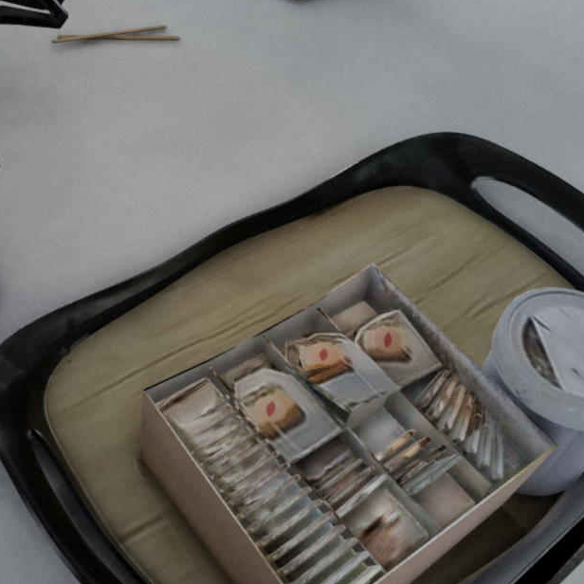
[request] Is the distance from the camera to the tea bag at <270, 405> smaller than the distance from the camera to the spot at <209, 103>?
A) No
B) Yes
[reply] B) Yes
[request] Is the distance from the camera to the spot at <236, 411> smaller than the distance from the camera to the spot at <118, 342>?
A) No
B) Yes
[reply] B) Yes
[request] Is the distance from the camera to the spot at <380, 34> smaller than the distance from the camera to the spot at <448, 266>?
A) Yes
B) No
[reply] B) No
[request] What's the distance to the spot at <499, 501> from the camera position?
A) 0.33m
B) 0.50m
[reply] B) 0.50m
